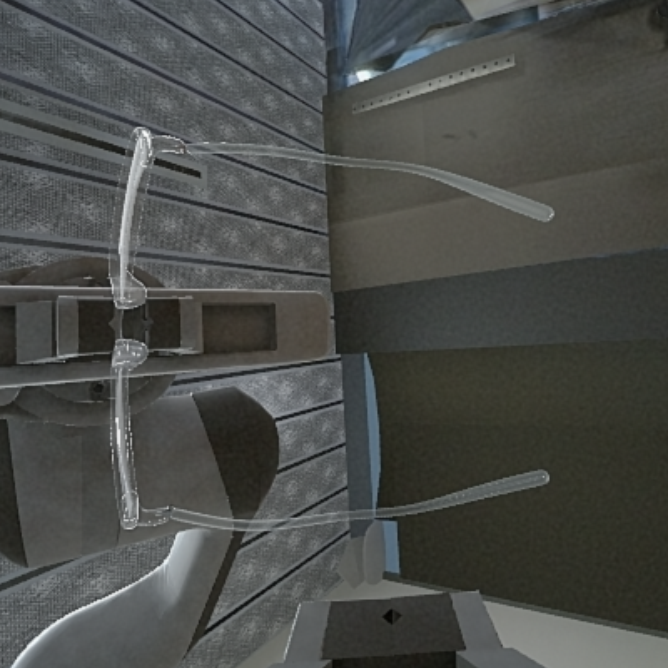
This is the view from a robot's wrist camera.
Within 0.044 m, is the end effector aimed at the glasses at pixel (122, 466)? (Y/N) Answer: N
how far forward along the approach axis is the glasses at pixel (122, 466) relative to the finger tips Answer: around 5.3 cm
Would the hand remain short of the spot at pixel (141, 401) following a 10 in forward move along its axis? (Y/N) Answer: N
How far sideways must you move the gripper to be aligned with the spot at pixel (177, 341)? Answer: left 6.9 cm
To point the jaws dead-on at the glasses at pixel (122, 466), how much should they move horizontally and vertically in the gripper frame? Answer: left 7.2 cm and up 1.5 cm
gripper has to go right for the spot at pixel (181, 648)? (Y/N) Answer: N
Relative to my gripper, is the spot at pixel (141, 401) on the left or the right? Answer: left
